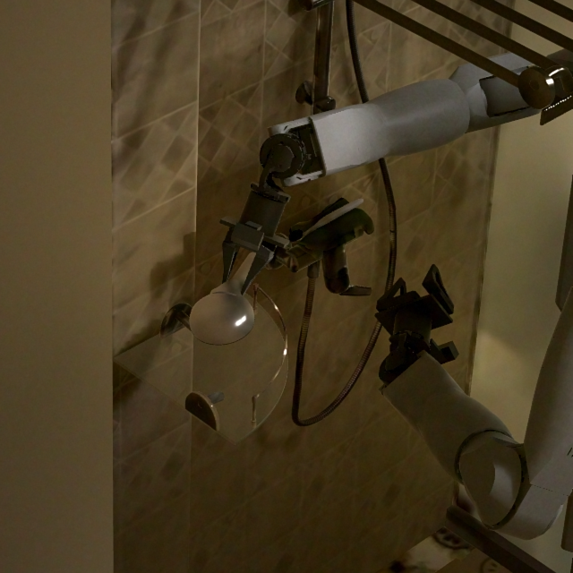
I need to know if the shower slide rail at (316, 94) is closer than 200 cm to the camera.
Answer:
No
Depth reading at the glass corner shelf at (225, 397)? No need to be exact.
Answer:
338 cm
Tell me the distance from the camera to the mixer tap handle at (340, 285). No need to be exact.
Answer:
390 cm
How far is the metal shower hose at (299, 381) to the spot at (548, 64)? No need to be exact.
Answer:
146 cm
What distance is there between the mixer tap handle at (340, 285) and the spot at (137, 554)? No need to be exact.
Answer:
58 cm
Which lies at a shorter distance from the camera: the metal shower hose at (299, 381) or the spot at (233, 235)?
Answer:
The spot at (233, 235)
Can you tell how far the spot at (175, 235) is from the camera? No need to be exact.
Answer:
342 cm
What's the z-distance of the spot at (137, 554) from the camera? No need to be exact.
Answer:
374 cm
